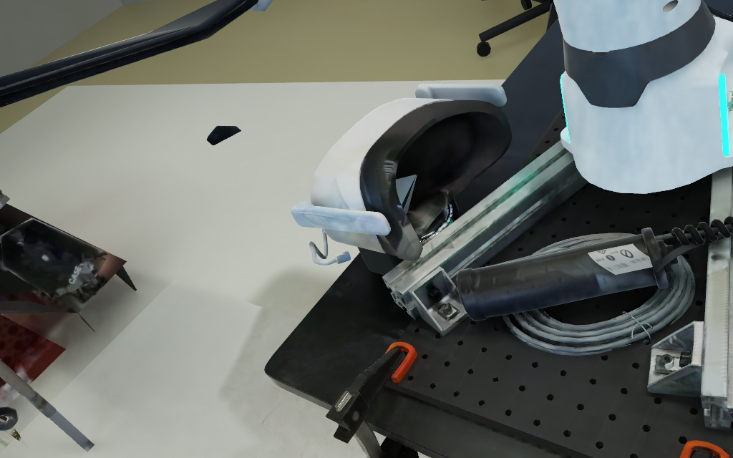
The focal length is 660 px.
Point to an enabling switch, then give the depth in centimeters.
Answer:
[643,261], 53.4 centimeters

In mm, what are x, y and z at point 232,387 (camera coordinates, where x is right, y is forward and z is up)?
(-360, 1790, -427)

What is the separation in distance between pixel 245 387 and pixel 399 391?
1241 millimetres

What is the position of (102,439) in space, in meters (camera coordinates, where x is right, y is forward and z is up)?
(-0.725, 1.825, -0.579)

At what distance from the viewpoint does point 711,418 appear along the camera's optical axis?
18.17 inches

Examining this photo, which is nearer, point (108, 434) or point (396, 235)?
point (396, 235)

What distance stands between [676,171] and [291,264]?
1631 mm

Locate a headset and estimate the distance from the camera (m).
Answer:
(392, 154), 0.629 m

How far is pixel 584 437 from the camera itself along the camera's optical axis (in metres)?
0.50

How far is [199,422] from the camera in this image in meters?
1.74

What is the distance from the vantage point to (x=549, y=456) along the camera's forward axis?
1.678ft

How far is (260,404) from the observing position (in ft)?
5.59

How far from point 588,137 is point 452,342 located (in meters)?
0.23

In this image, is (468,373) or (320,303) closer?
(468,373)

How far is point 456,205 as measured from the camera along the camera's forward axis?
77.5 centimetres

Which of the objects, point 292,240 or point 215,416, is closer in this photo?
point 215,416

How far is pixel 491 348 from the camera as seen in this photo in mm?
596

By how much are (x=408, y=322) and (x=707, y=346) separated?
0.940 ft

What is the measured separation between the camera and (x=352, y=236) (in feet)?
2.13
